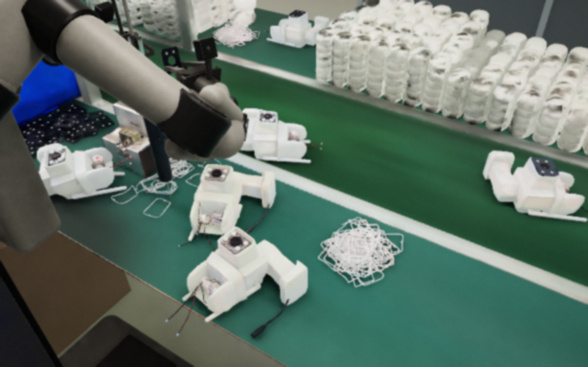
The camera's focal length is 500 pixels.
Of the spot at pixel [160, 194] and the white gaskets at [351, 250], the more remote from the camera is the spot at pixel [160, 194].
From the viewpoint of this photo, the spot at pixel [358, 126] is 140.8 cm away.
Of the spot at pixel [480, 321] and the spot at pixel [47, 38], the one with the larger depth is the spot at pixel [480, 321].
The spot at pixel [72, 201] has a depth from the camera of 117.8 cm.
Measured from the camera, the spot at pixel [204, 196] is 106.9 cm away.
